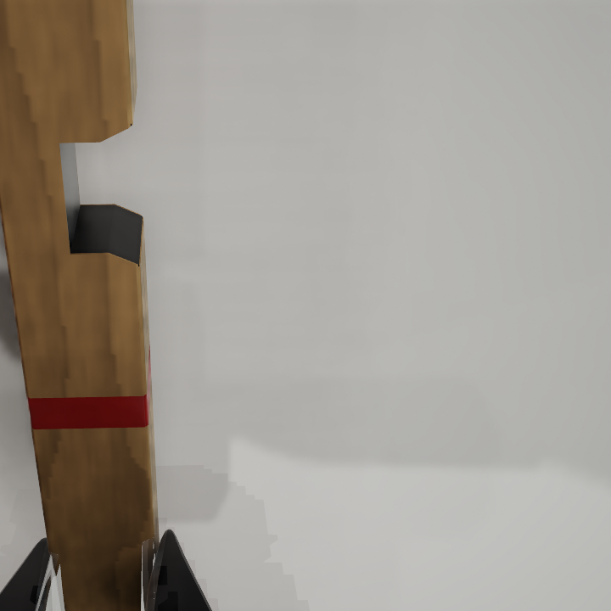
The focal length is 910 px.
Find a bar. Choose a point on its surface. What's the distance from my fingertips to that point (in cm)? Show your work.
Where the fingertips would meet: at (108, 568), depth: about 10.8 cm
Bar: at (92, 372), depth: about 8.8 cm
Forward = object depth - fingertip depth = 8.8 - 10.8 = -2.0 cm
Right of the fingertips: about 0.0 cm
Down from the fingertips: about -2.5 cm
Distance = sqrt(forward^2 + right^2 + down^2) = sqrt((-2.0)^2 + 0.0^2 + (-2.5)^2) = 3.2 cm
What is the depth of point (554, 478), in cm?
15.4
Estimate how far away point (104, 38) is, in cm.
7.1
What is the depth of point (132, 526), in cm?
10.0
